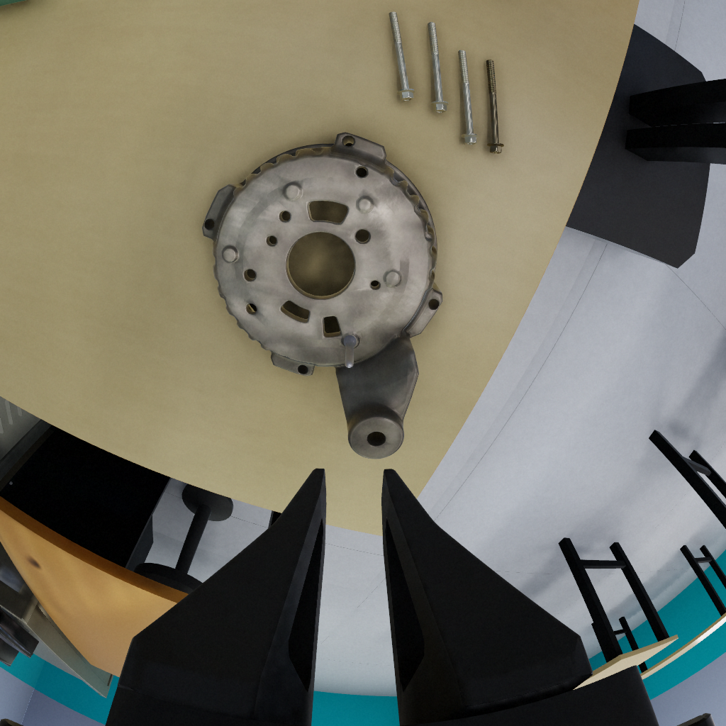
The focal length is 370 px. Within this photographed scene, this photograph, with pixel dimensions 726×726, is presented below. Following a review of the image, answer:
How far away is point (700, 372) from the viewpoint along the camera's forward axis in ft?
3.702

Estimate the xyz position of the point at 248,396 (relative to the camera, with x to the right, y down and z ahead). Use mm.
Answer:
(-85, 25, 260)

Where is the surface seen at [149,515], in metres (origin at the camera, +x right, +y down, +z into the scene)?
(-0.397, 0.284, 0.561)

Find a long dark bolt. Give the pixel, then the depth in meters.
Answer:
[493,110], 0.173 meters

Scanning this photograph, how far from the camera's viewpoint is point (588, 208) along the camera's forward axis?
0.653 m

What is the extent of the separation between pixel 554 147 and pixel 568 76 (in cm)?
5.6

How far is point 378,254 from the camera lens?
0.177 metres

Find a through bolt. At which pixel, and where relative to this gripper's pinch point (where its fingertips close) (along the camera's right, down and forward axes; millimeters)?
(394, 21), offset (21, -238, 42)

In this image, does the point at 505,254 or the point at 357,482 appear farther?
the point at 357,482

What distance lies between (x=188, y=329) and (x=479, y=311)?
7.90 inches

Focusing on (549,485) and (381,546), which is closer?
(549,485)

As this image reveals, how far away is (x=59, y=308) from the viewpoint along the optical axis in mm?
223

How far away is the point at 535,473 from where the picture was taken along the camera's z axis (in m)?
1.301

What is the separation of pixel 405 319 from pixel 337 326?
0.060 meters

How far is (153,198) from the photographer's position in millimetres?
195

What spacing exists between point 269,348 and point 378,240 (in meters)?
0.083

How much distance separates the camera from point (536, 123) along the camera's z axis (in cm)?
18.0

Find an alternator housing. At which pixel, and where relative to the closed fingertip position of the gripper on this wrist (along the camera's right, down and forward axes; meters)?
(369,350), offset (0.006, -0.044, 0.094)

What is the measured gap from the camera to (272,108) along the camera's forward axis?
176mm
